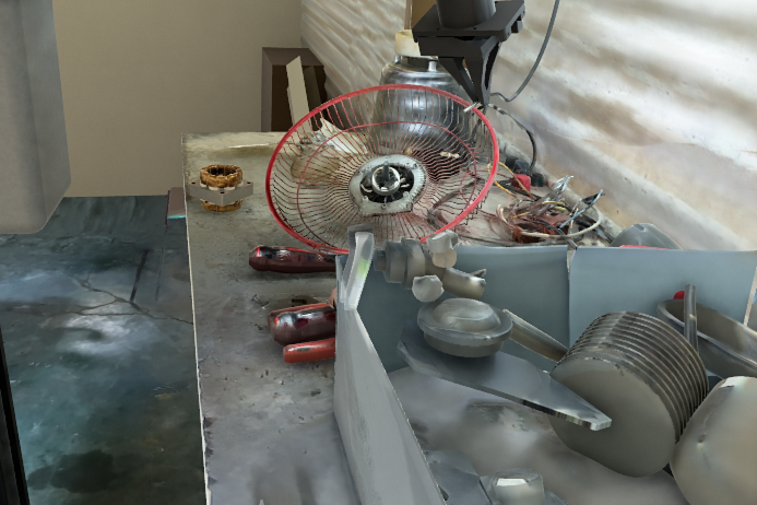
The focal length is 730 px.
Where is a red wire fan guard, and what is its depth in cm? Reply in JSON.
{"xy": [382, 195], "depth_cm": 89.9}
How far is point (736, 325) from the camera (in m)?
0.566
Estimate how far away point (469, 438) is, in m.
0.488
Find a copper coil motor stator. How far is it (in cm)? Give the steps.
Location: (225, 179)
Edges: (202, 168), (241, 207)
Span in pixels = √((241 - 202)² + (207 - 168)²) = 55 px
Physical span ≈ 7.1 cm
Depth = focal length × physical span / span in pixels = 730 × 7.1 / 55 = 94.2 cm
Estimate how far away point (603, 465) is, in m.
0.473
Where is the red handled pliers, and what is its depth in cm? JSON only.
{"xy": [299, 355], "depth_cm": 63.1}
